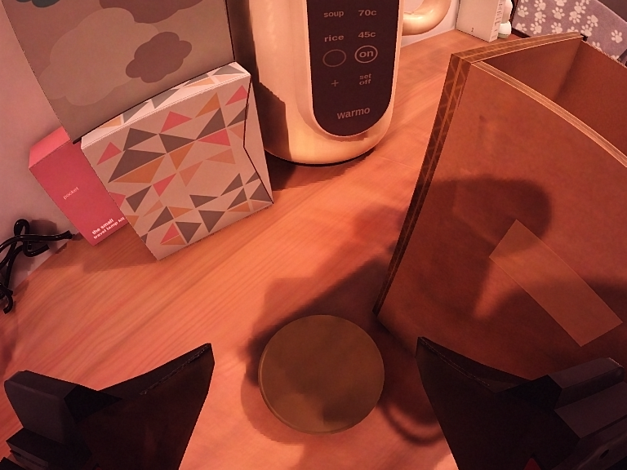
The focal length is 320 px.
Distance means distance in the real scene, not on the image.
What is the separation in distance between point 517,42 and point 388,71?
138 millimetres

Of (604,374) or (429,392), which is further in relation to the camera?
(429,392)

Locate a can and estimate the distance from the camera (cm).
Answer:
[339, 390], 15.5 cm

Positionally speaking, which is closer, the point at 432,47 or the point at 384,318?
the point at 384,318

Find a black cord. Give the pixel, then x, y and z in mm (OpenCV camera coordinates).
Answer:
(42,238), at (-245, 3, 218)

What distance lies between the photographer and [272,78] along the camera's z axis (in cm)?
21.8

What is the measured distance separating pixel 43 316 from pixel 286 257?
0.758 feet

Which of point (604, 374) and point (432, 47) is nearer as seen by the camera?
point (604, 374)

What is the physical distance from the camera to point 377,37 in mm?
187

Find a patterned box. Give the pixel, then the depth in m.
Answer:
(169,197), 0.206 m

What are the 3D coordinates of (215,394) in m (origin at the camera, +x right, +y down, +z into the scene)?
(-0.063, 0.102, 0.183)

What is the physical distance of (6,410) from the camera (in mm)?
156

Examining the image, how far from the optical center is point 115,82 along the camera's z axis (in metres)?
0.146

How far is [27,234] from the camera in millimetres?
207

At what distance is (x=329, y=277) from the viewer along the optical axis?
23.1 centimetres

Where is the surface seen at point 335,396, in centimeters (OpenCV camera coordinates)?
(1.2, 8.4, 15.3)

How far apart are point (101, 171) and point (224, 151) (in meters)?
0.082

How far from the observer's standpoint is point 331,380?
158 mm

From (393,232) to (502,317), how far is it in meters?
0.149

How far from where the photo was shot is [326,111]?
223 millimetres
